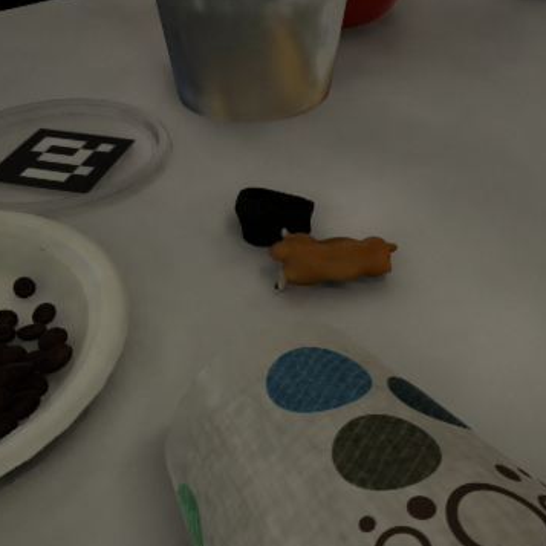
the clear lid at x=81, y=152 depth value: 0.359 m
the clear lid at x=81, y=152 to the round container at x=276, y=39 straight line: 0.111 m
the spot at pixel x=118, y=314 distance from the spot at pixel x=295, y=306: 0.067 m
